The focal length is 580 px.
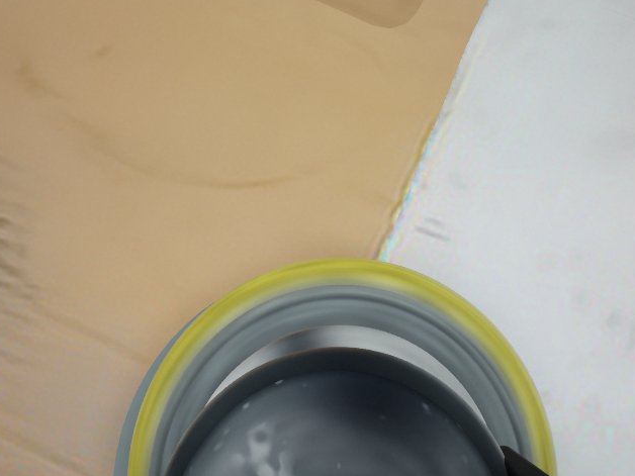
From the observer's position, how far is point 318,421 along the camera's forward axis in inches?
3.65

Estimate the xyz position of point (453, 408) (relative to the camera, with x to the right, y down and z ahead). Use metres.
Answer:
(0.022, 0.028, 0.096)

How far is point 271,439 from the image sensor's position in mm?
93

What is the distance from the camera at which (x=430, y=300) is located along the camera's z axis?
0.517 ft

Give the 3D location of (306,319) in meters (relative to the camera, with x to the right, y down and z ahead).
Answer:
(-0.003, 0.021, 0.147)

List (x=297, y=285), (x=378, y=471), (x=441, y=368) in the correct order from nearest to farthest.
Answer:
1. (x=378, y=471)
2. (x=441, y=368)
3. (x=297, y=285)

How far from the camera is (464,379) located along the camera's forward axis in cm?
14.2

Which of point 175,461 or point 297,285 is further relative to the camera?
point 297,285

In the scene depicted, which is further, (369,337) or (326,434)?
(369,337)

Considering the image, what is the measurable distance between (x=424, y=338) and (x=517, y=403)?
0.030 meters

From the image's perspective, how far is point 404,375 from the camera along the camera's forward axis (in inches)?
3.85

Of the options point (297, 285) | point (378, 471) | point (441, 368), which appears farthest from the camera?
point (297, 285)

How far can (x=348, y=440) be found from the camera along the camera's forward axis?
0.091 metres

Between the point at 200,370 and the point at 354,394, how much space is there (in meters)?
0.066

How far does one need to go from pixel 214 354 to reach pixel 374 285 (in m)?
0.046

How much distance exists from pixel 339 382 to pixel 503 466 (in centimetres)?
3.0

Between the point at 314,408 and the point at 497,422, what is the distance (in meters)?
0.067

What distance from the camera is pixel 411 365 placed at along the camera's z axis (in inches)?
3.96

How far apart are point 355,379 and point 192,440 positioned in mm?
28

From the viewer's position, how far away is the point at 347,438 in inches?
3.60

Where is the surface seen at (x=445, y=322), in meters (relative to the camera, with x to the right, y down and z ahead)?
(0.033, 0.022, 0.151)

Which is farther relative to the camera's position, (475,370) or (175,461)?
(475,370)

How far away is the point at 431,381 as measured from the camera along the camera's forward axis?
0.323ft
